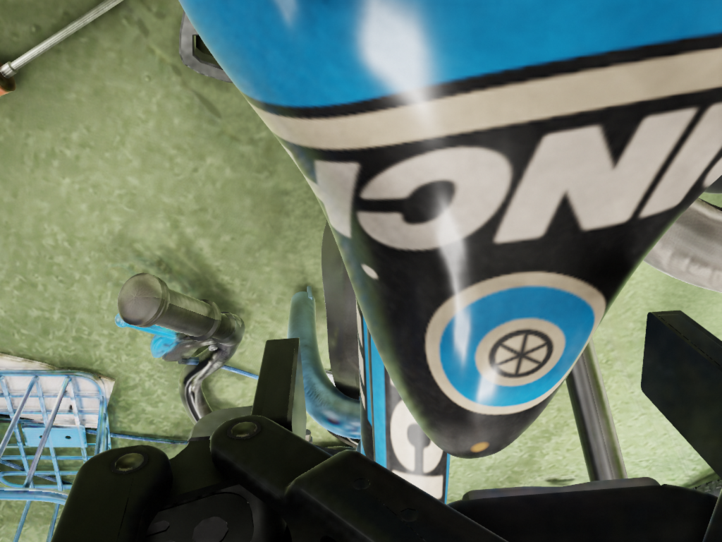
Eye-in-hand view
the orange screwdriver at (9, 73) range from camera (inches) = 18.3
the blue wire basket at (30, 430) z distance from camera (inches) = 27.7
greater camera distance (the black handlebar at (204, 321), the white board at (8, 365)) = white board
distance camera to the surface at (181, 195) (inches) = 22.1
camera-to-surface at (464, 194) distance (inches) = 4.6
